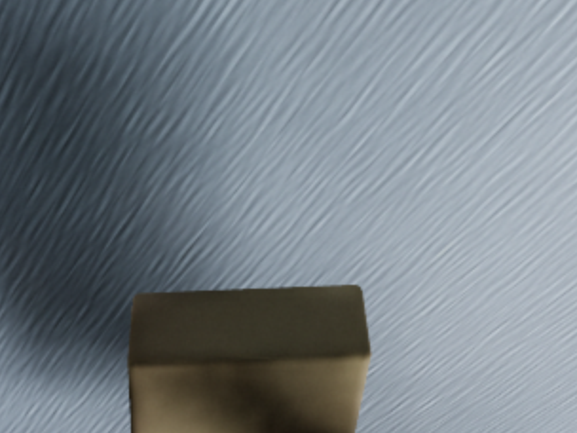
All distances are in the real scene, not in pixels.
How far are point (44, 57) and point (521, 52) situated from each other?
0.059m

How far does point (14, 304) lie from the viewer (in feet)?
0.469

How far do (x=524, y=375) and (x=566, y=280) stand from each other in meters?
0.026

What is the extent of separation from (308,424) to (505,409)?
0.071 metres

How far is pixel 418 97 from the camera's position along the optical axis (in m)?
0.118

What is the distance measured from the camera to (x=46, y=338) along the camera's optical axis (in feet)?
0.491

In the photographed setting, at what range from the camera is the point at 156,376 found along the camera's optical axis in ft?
0.335

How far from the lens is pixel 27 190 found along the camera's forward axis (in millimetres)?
126

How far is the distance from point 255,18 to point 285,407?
0.047 metres

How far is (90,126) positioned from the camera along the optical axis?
118 millimetres

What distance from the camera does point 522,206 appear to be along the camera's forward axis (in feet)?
0.435

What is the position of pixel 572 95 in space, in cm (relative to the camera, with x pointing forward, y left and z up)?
(11.9, -3.6, 1.5)

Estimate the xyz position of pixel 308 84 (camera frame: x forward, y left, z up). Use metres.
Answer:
(0.115, -0.002, 0.017)

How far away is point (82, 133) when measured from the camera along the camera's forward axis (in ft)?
0.390

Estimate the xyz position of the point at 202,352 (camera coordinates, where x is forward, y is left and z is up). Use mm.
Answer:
(101, 10, -15)

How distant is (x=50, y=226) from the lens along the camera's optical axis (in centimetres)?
13.1
